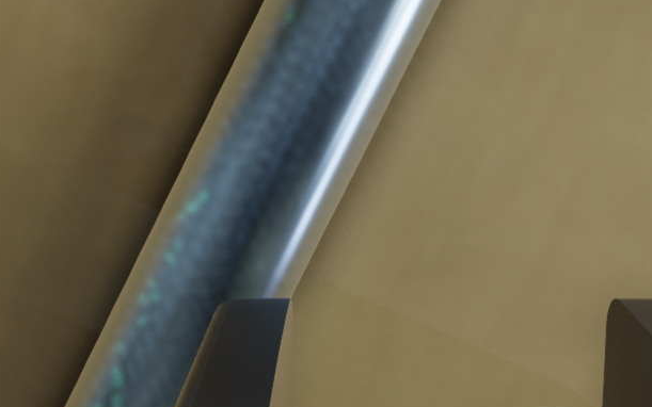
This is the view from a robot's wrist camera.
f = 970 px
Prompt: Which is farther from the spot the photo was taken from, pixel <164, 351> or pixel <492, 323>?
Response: Pixel <492, 323>.

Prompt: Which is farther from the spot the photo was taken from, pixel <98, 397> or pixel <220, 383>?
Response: Pixel <98, 397>.

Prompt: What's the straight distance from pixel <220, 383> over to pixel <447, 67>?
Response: 8.0 cm.

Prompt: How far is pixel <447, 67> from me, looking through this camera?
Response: 14.0 cm.

